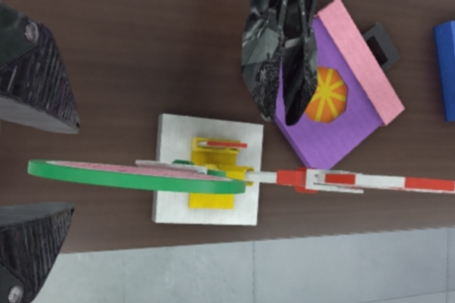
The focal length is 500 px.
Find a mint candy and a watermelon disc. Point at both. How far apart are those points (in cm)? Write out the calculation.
Mint candy: pixel (438, 187), depth ≈ 33.0 cm
Watermelon disc: pixel (142, 176), depth ≈ 25.2 cm
Offset across the image ≈ 17.8 cm
Depth offset = 33.0 - 25.2 = 7.8 cm
Straight-line distance = sqrt(offset across the image^2 + depth offset^2) = sqrt(17.8^2 + 7.8^2) = 19.4 cm
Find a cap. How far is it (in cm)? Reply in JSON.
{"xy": [371, 79], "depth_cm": 59.5}
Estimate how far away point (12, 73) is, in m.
0.136
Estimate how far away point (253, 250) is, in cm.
154.4
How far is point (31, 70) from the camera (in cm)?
14.5
